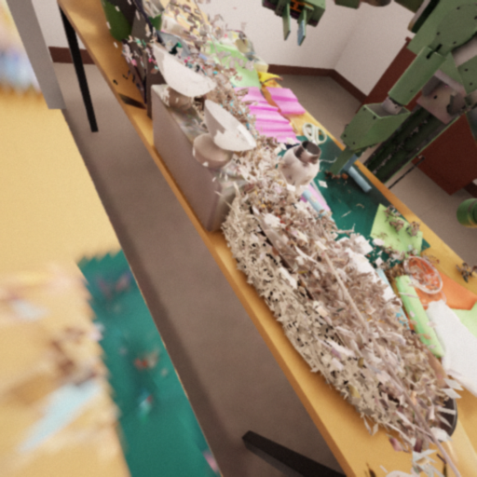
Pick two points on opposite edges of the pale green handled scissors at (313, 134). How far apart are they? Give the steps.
True size ≈ 8.6 cm
Endpoints: (301, 128), (326, 140)
Apparent size = √((326 - 301)² + (140 - 128)²) = 28 px
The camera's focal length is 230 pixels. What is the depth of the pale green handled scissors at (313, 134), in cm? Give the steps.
Depth = focal length × true size / apparent size = 230 × 8.6 / 28 = 70.6 cm
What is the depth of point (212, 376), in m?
0.936
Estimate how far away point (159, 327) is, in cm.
97.6
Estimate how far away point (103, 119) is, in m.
1.557
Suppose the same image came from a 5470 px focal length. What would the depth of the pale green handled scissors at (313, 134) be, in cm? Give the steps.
Depth = focal length × true size / apparent size = 5470 × 8.6 / 28 = 1680.1 cm
